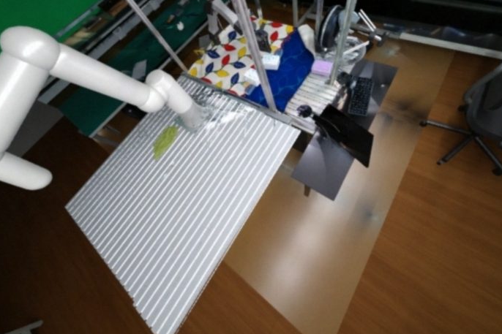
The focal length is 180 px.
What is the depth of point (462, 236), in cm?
132.6
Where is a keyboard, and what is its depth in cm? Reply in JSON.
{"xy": [361, 91], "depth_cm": 112.8}
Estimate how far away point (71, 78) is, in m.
0.609
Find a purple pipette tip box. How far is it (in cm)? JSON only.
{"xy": [319, 66], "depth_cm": 120.8}
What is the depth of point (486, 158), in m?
1.484
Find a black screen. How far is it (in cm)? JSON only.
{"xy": [364, 141], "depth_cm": 100.0}
